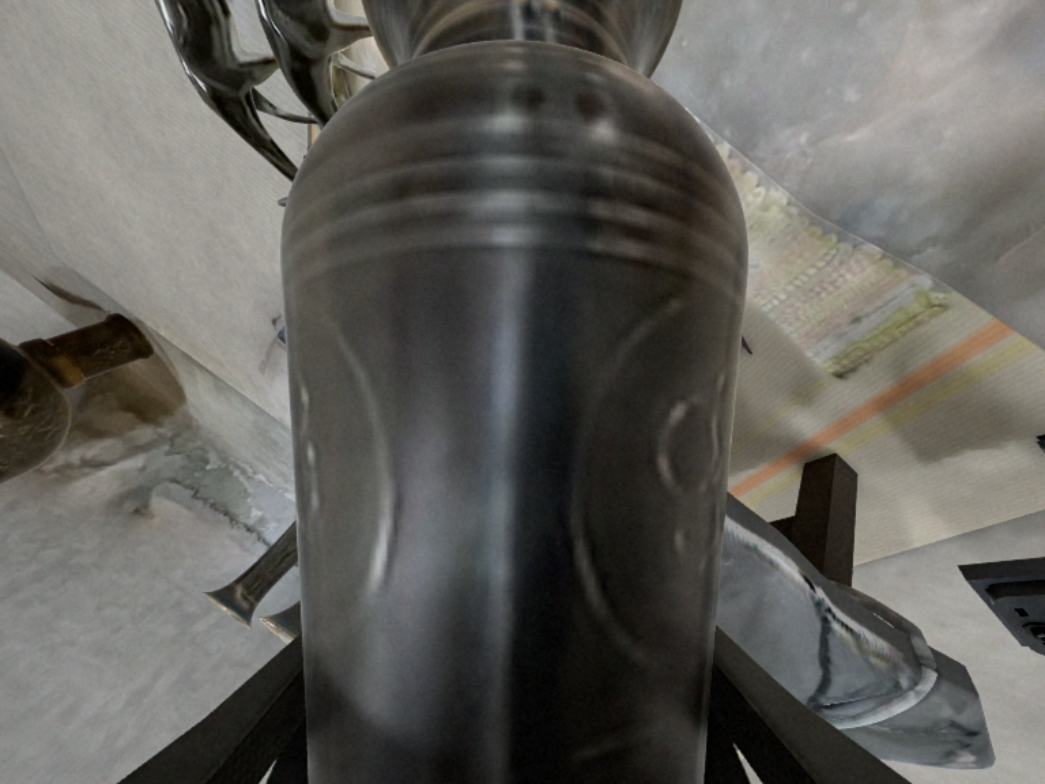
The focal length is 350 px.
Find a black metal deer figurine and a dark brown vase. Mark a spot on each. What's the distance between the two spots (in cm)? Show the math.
Black metal deer figurine: at (233, 72), depth ≈ 27.1 cm
Dark brown vase: at (41, 395), depth ≈ 74.8 cm
Offset in the image plane ≈ 85.5 cm
Depth offset = 74.8 - 27.1 = 47.7 cm
Distance = √(offset in the image plane² + depth offset²) = √(85.5² + 47.7²) = 97.9 cm
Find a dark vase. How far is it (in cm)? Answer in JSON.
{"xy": [242, 606], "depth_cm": 61.4}
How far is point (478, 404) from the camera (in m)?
0.037
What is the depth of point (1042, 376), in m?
0.274
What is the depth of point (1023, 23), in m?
0.199
